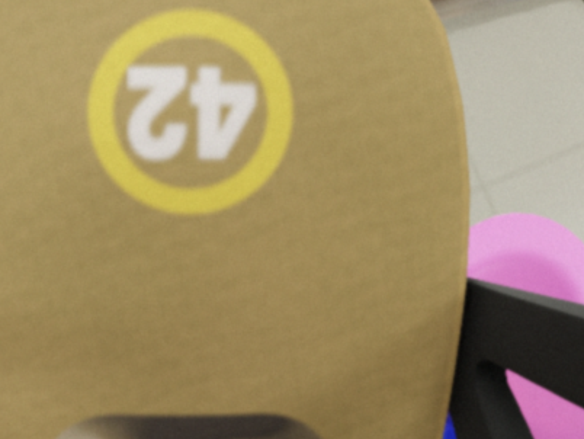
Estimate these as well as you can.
1. What distance separates the brown flip flop located at column 192, row 45 from the spot at column 57, row 118? Round it. Use a full sentence.
The straight-line distance between the brown flip flop located at column 192, row 45 and the spot at column 57, row 118 is 2 cm.
2. Which is closest to the camera between the spot at column 254, row 201 and the spot at column 546, row 433? Use a full sentence.
Of the spot at column 254, row 201 and the spot at column 546, row 433, the camera is closer to the spot at column 254, row 201.
3. Estimate depth: the brown flip flop located at column 192, row 45. Round it. Use a full sentence.
The camera sees the brown flip flop located at column 192, row 45 at a depth of 6 cm.
4. Please tell me the depth of the spot at column 230, row 314 as seen from the camera. Round it. Use a full sentence.
The spot at column 230, row 314 has a depth from the camera of 7 cm.
5. So how far away from us is the spot at column 35, row 195 in this picture? Round it. Use a full sentence.
From where the picture was taken, the spot at column 35, row 195 is about 6 cm away.
6. distance camera the spot at column 35, row 272
Round it. Use a full sentence.
The spot at column 35, row 272 sits 7 cm from the camera.
